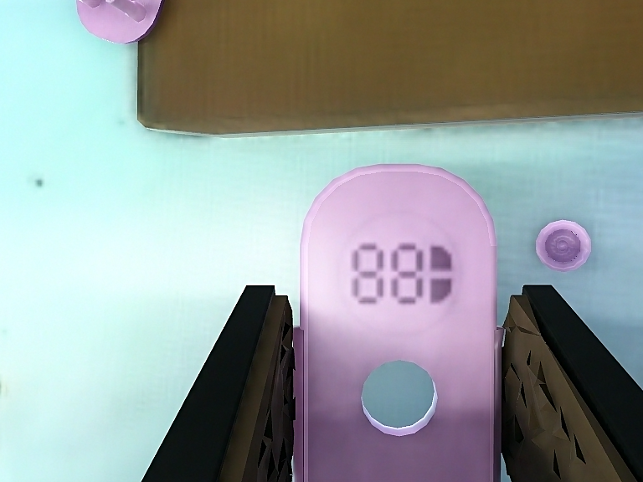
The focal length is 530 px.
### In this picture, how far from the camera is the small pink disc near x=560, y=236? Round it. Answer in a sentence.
It's roughly 0.12 metres from the lens.

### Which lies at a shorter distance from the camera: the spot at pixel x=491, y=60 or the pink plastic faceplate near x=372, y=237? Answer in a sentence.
The pink plastic faceplate near x=372, y=237 is nearer the lens.

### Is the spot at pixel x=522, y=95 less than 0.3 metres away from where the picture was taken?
yes

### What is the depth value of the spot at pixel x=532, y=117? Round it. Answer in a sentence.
That's 0.11 metres.

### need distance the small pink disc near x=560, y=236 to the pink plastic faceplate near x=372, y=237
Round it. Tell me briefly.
Around 0.06 metres.

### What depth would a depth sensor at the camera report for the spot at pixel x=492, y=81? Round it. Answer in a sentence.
It's 0.12 metres away.

